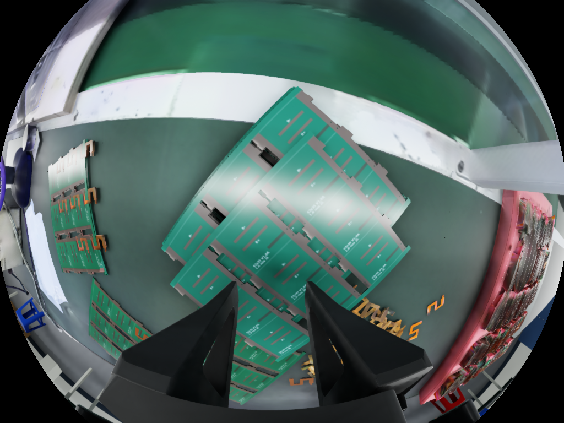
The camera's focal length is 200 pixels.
1. Give me the depth of the white rail at pixel column 377, row 120. Measure in cm.
That's 13.7 centimeters.
2. Who is nearer to the camera, point column 278, row 139 or point column 129, row 202?
Closer: point column 278, row 139
3. Compute the depth of point column 351, row 221 in camera coordinates. Measure in cm.
Its depth is about 12.4 centimeters.
4. What distance is the grey post at pixel column 483, row 171 from the camera at in cm?
About 12.3 centimeters from the camera.
5. the camera and the green circuit board panel at pixel column 73, row 167 more than 6 centimeters apart? Write 1 for yes and 0 for no.
1
6. What distance is point column 80, row 184 from the camera at in cm?
About 13.5 centimeters from the camera.
7. Work out how far point column 274, row 317 is from the camera's viewpoint. Measure in cm.
13.3 centimeters from the camera.
8. Estimate depth: point column 121, row 73. Measure in cm.
Roughly 12.7 centimeters from the viewpoint.
